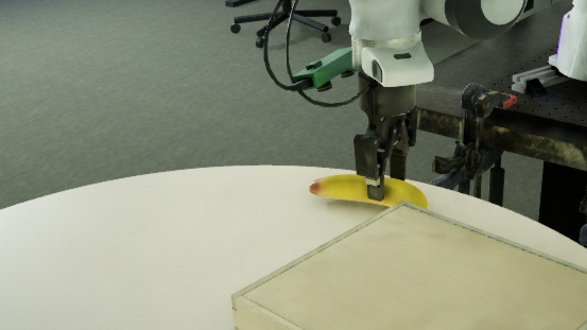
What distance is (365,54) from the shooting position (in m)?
1.029

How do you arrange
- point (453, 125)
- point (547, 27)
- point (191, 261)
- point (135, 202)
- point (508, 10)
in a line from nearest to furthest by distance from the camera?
point (508, 10), point (191, 261), point (135, 202), point (453, 125), point (547, 27)

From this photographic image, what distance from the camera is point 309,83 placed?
3.472 ft

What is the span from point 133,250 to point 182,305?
149 millimetres

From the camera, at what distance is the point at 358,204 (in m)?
1.153

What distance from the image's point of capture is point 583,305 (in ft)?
2.682

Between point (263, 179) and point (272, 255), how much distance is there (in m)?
0.220

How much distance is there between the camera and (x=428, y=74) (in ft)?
3.271

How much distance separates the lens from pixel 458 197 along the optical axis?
1.156m

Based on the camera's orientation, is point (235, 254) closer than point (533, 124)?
Yes

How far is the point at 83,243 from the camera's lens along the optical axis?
109.1 cm

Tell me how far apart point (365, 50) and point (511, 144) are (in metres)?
0.341

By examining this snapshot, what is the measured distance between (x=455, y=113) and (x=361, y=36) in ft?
1.096

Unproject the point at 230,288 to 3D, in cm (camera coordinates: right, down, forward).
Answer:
(-7.3, 14.3, 97.7)

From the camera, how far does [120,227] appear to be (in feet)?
3.692

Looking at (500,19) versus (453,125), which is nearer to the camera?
(500,19)

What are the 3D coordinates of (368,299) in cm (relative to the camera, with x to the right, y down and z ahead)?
(7.6, 13.6, 84.5)

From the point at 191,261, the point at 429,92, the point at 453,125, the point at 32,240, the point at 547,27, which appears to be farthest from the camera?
the point at 547,27

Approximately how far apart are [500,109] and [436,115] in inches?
3.85

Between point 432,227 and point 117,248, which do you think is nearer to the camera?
point 432,227

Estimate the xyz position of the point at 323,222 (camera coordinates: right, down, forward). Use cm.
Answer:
(3.9, 7.6, 111.1)

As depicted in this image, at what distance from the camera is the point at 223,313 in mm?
930

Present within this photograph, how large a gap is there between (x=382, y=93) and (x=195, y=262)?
0.313 m
